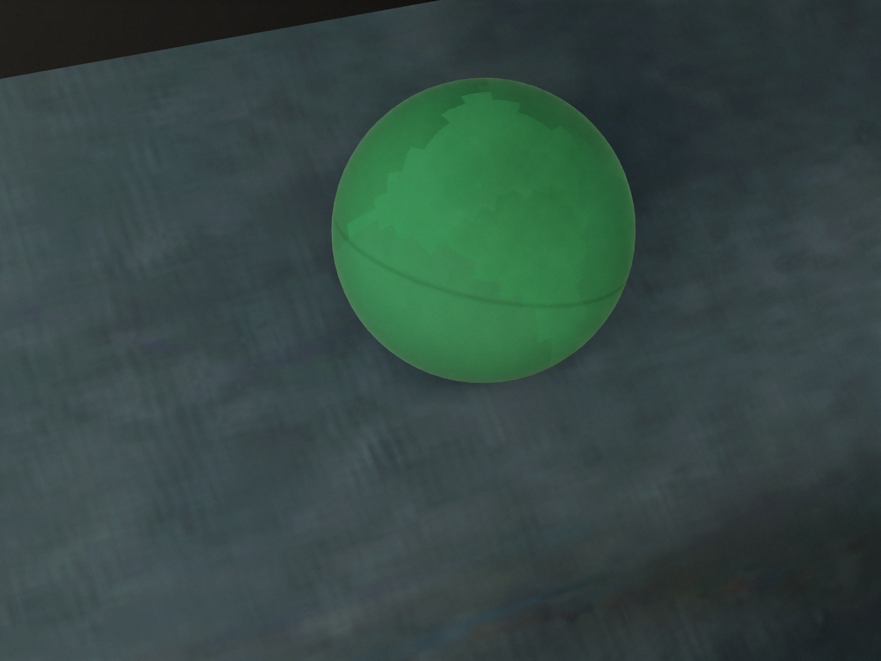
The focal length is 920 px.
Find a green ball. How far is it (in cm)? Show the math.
Location: (489, 234)
Edges: (483, 77), (483, 382)
Size in pixels = 382 - 77 = 305 px
Real size ≈ 6.1 cm
Depth = focal length × real size / size in pixels = 920 × 6.1 / 305 = 18.4 cm
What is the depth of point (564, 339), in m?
0.184
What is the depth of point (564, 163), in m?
0.174
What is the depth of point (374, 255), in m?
0.178
